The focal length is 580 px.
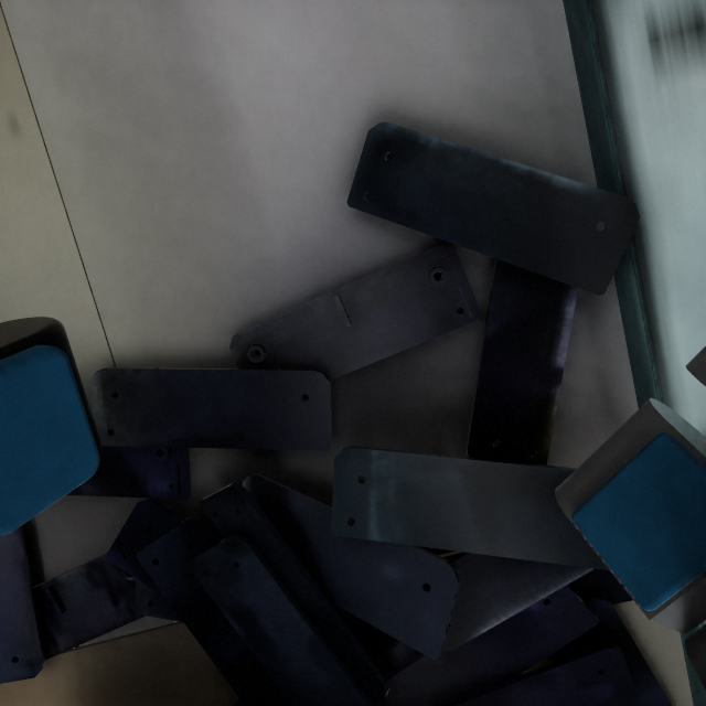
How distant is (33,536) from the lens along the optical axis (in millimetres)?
224

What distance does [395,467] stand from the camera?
17.0cm

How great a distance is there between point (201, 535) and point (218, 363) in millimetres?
60

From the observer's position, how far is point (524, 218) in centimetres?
17.3

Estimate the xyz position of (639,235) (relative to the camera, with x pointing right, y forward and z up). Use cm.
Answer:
(8.3, 16.9, 3.4)

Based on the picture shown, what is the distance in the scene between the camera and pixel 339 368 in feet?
0.657

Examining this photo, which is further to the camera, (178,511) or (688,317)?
(178,511)

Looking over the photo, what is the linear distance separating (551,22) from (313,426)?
0.490 ft

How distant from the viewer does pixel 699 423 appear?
175 mm

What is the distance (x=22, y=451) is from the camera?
77 mm

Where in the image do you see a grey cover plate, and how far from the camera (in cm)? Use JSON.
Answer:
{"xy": [473, 505], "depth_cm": 16.7}

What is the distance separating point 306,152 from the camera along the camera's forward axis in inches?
7.63

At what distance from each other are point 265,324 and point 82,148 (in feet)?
0.288

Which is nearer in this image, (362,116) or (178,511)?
(362,116)

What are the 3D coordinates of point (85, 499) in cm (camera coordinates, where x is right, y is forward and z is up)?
(-10.1, 22.0, -5.5)

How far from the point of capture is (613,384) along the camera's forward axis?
0.644ft

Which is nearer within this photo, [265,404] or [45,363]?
[45,363]

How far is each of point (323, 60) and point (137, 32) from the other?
6.3 centimetres
